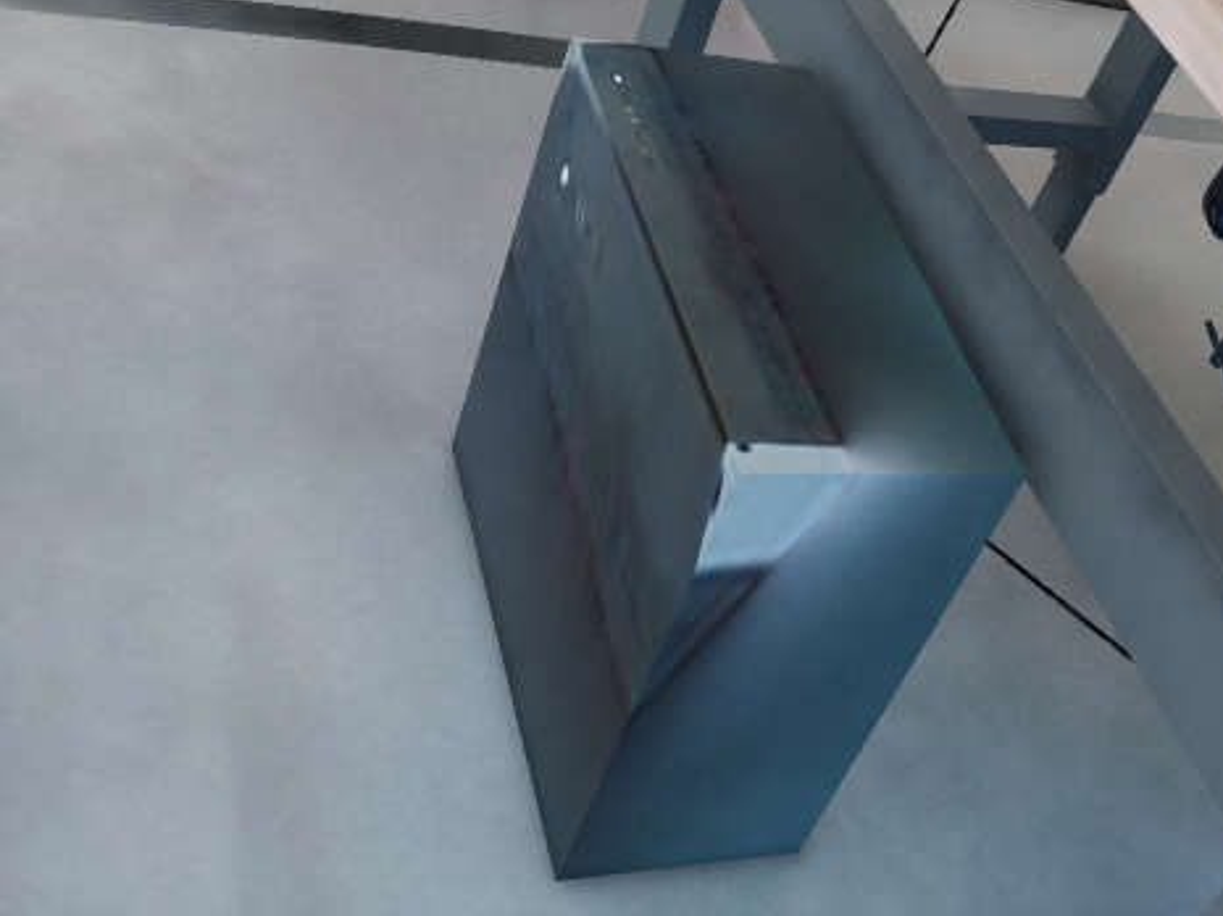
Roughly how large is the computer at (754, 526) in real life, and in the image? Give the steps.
Physical size: about 63.4 cm
Opposite edges: (639, 44), (823, 811)
Size in the image = sqrt((823 - 639)^2 + (811 - 44)^2) = 789 px
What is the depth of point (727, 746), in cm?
126.9
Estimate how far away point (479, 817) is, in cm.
134.9
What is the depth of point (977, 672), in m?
1.663
